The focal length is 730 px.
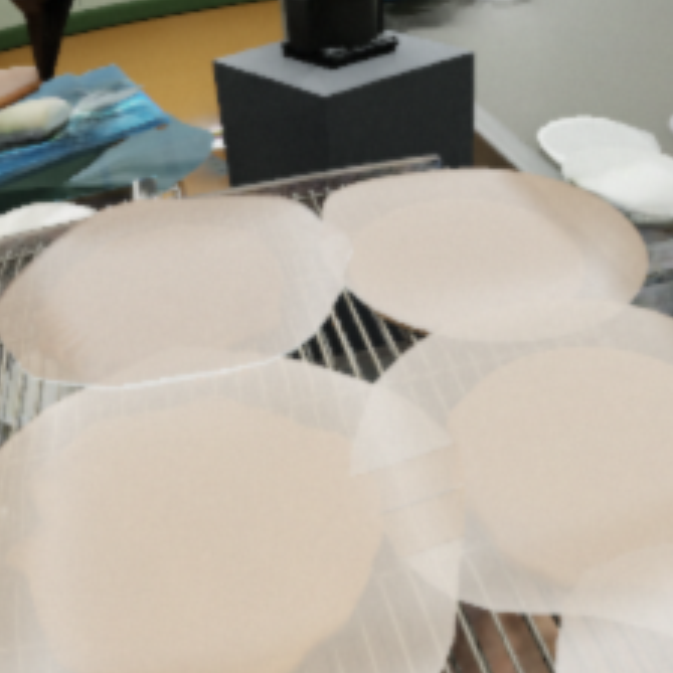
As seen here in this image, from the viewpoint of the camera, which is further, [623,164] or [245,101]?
[623,164]

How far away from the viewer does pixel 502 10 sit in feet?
4.246

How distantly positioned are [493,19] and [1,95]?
3.415 feet

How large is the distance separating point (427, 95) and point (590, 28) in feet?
2.891

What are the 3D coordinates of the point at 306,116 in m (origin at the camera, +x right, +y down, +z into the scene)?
(-0.020, -0.143, 0.458)

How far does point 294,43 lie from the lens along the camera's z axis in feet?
1.594

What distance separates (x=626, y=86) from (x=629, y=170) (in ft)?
1.150

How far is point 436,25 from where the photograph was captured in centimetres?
120.8

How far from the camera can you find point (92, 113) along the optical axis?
1623 mm

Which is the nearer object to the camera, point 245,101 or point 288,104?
point 288,104

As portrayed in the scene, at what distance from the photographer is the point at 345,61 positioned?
1.577ft

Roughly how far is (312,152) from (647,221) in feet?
1.049

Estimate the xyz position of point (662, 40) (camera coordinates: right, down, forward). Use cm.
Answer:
(57.1, -51.9, 111.8)

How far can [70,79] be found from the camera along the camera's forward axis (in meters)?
1.891

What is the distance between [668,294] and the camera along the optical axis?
1.665 feet

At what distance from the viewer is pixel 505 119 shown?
830 millimetres

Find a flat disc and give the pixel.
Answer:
(76, 523)
